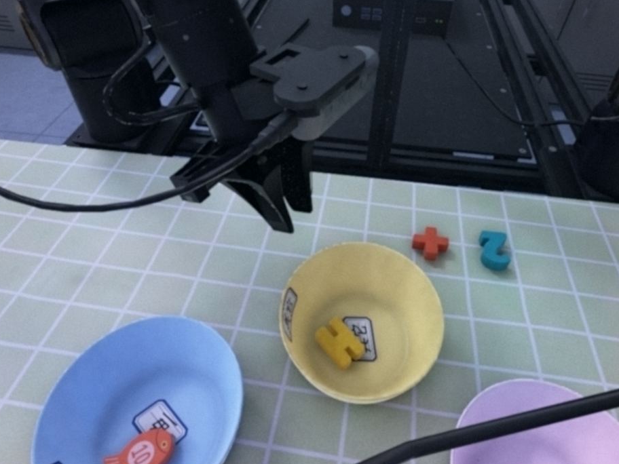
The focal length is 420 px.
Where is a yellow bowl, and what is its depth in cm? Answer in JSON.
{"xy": [347, 290], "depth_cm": 35.4}
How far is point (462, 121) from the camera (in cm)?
62.3
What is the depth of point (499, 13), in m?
0.874
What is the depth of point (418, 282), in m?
0.324
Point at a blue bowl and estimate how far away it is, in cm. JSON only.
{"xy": [132, 363], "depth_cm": 29.5}
